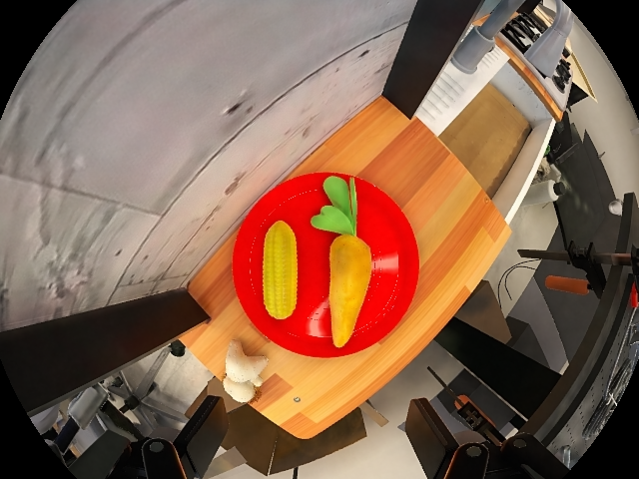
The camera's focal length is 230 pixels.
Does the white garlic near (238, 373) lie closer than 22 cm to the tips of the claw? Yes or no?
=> yes
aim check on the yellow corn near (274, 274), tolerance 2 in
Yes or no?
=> no
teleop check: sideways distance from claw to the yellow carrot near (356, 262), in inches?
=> 1.3 in right
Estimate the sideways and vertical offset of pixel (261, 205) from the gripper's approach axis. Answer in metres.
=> 0.055 m left, then 0.118 m up
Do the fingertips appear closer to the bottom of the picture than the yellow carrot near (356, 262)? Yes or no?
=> yes
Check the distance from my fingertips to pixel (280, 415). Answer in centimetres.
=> about 19.9 cm
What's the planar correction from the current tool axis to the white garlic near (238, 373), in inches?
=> 3.1 in left, then 1.8 in down
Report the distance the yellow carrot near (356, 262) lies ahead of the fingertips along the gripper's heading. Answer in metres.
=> about 0.097 m
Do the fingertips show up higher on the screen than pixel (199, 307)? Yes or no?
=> no
